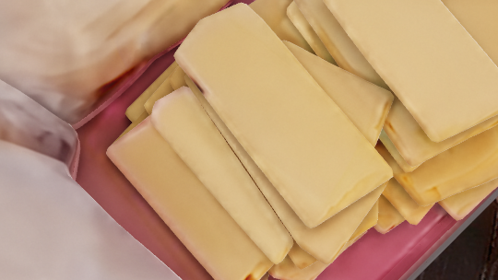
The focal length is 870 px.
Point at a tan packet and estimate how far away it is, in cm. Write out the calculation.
Location: (423, 43)
Opposite edges: (384, 81), (459, 22)
Size in the image = √((459 − 384)² + (81 − 22)²) = 95 px
Real size ≈ 11.6 cm
Depth = focal length × real size ÷ size in the image = 870 × 11.6 ÷ 95 = 106.2 cm
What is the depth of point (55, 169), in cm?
103.4
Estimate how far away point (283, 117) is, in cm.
101.3
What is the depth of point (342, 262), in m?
1.05
